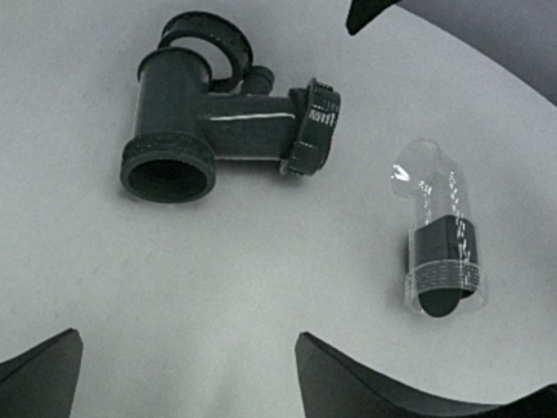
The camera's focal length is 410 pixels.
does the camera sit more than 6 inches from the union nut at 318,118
Yes.
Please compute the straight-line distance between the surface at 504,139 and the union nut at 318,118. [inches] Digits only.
10.3
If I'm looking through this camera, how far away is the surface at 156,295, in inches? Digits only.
9.1
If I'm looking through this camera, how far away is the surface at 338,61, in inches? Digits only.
14.3
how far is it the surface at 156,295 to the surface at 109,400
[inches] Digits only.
2.7
